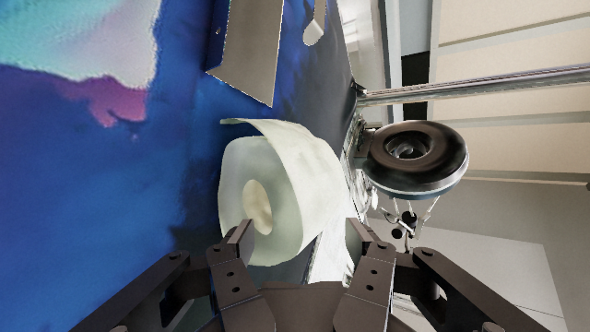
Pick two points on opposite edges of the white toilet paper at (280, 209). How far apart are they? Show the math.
Actual size ≈ 13.1 cm
Edges: (279, 262), (283, 121)
Apparent size = √((283 - 279)² + (262 - 121)²) = 141 px
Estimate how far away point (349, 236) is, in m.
0.136
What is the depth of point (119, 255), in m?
0.138
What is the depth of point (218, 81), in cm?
20.0
